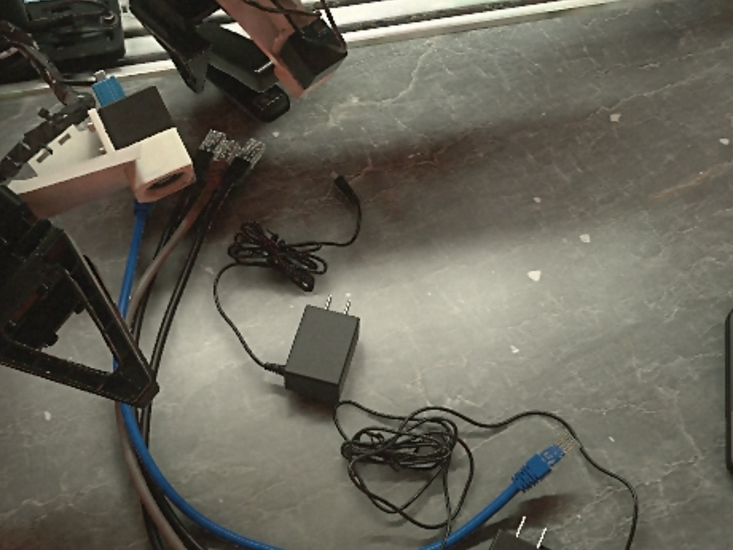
(1) Any idea how far the blue ethernet cable seen at x=161, y=479 is from the black power adapter seen at x=322, y=365 in millimeters? Reply in plain English.
Solution: They're about 115 mm apart.
(2) Please give distance of pixel x=421, y=13 from pixel x=670, y=322. Measure in millimeters. Reply in plain English.
Solution: The distance is about 324 mm.
(3) What distance is pixel x=196, y=231 from the camera at in millimeters? Reply in plain English.
Solution: About 684 mm from the camera.
(4) Which of pixel x=599, y=131 and the blue ethernet cable seen at x=161, y=479 is at the greater distance from the camera? Reply in plain English.
Solution: Pixel x=599, y=131 is deeper.
(5) Checking: how far is the black power adapter seen at x=322, y=365 from my camera right now in millimeters? Reply in plain English.
Solution: Around 604 mm.
(6) Is pixel x=421, y=13 further away from the camera than pixel x=547, y=268? Answer yes or no.
Solution: Yes
